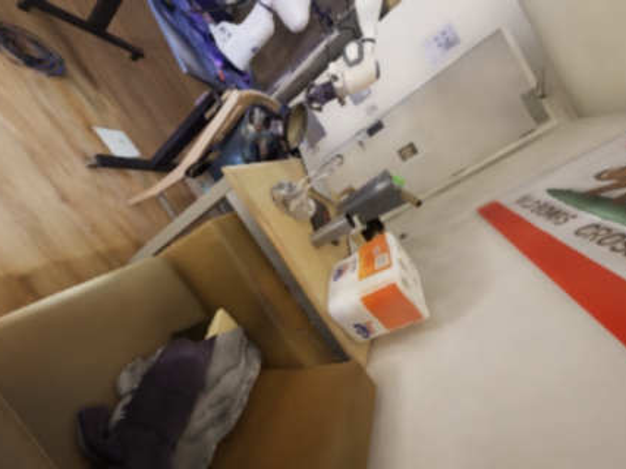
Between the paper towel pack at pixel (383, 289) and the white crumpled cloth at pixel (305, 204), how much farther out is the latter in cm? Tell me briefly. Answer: Approximately 24.6 centimeters.
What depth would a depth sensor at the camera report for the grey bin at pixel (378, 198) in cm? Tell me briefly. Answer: Roughly 141.0 centimeters.
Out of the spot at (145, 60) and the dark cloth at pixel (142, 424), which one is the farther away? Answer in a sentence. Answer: It's the spot at (145, 60).
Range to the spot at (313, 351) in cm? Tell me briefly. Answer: Estimated at 94.0 centimeters.
